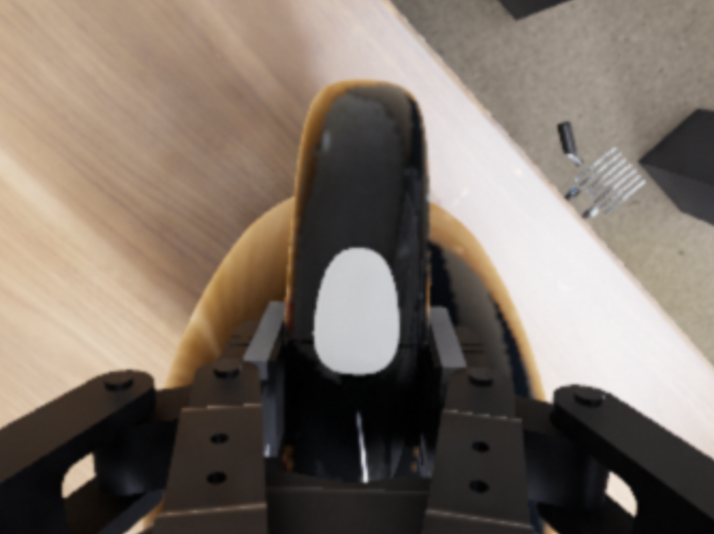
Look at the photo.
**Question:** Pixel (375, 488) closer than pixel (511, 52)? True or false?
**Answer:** True

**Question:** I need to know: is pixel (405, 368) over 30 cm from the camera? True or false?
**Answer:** False

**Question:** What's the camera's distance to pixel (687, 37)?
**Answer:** Maybe 115.0 cm.

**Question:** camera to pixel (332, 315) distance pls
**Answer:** Looks like 12.2 cm.

